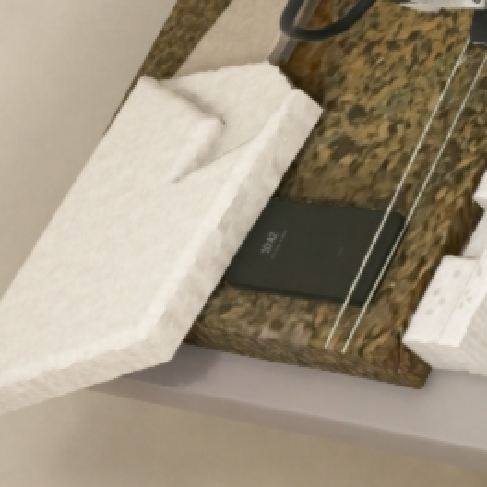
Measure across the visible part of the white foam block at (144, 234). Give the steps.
Actual span ~ 30.7 cm
Edges: (39, 402), (253, 63)
Span in the image = sqrt((253 - 39)**2 + (402 - 63)**2) = 401 px
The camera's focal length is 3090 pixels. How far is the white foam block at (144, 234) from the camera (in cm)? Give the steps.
Depth = focal length * actual span / span in the image = 3090 * 30.7 / 401 = 236.6 cm
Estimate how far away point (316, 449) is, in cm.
286.2
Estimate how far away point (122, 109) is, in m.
2.443
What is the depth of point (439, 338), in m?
2.161
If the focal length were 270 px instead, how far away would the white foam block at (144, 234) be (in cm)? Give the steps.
Depth = focal length * actual span / span in the image = 270 * 30.7 / 401 = 20.7 cm
